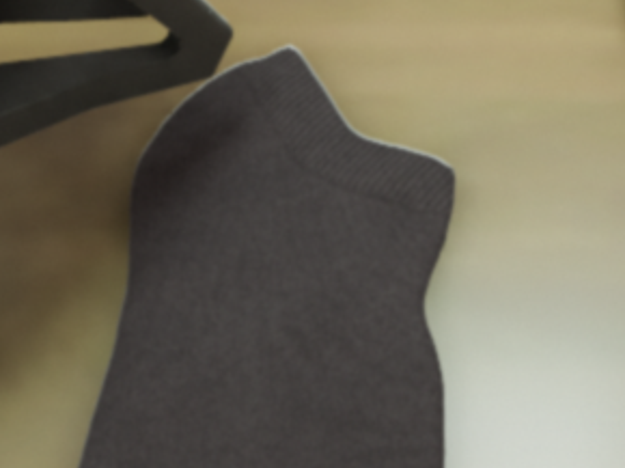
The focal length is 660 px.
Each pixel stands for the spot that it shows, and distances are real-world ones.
Prompt: Report the point-to-point distance between the spot at (117, 115) and the spot at (276, 197).
Response: 62 mm.

Prompt: Report the point-to-point distance between the spot at (227, 270) and the spot at (235, 37).
Response: 88 mm.

Prompt: Report the point-to-point distance between the spot at (505, 102) and the spot at (498, 197).
Response: 34 mm.

Prompt: Depth-wise, which is further back, the spot at (498, 197) or the spot at (235, 37)?
Response: The spot at (235, 37).

Prompt: closer one? the spot at (117, 115) / the spot at (227, 270)
Response: The spot at (227, 270).

